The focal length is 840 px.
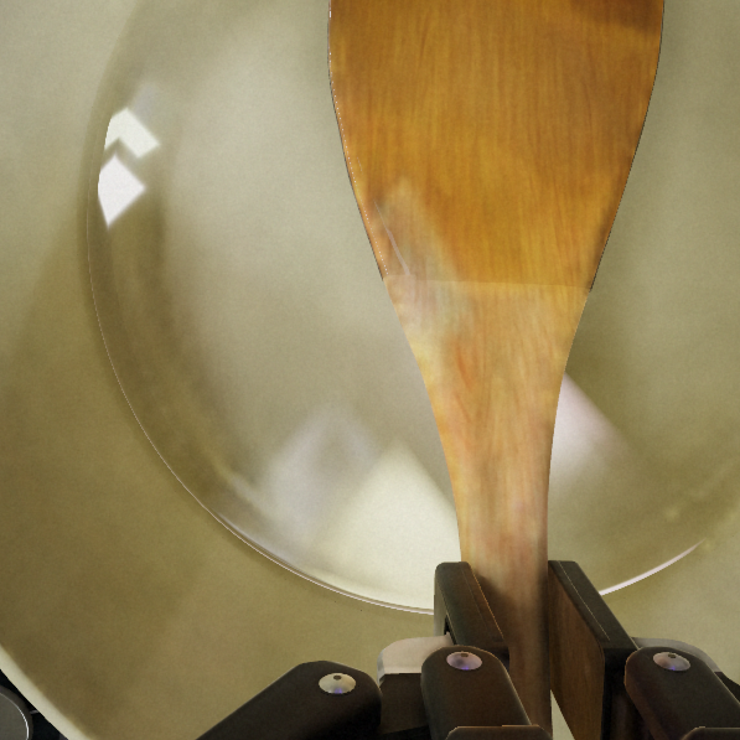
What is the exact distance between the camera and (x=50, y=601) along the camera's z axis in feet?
0.574

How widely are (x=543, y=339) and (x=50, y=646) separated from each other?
0.118m

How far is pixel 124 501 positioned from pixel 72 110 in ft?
0.323

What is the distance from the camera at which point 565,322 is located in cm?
17.6

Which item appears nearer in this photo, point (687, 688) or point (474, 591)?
point (687, 688)

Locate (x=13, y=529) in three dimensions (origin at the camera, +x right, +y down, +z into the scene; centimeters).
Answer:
(-7.4, 3.3, 17.4)

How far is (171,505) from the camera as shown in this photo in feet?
0.775

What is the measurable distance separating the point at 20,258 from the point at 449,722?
0.144 meters

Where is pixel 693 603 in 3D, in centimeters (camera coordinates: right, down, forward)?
(9.2, 6.7, 24.0)

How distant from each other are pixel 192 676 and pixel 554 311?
0.388 ft

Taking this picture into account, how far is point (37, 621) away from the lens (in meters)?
0.169

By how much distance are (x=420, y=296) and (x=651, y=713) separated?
92 millimetres

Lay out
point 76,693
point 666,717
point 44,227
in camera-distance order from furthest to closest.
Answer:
point 44,227
point 76,693
point 666,717

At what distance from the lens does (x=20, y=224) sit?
0.190m

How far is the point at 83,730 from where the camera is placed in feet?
0.537

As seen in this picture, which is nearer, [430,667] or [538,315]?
[430,667]

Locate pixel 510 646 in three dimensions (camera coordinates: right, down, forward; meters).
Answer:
(0.025, 0.050, 0.152)

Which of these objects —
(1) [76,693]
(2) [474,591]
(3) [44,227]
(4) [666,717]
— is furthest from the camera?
(3) [44,227]

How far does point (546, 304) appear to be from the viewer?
0.577 feet

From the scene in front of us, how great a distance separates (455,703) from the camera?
0.349 feet

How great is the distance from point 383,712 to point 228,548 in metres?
0.137

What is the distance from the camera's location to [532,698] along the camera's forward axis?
0.150 metres

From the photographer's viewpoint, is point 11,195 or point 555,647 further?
point 11,195
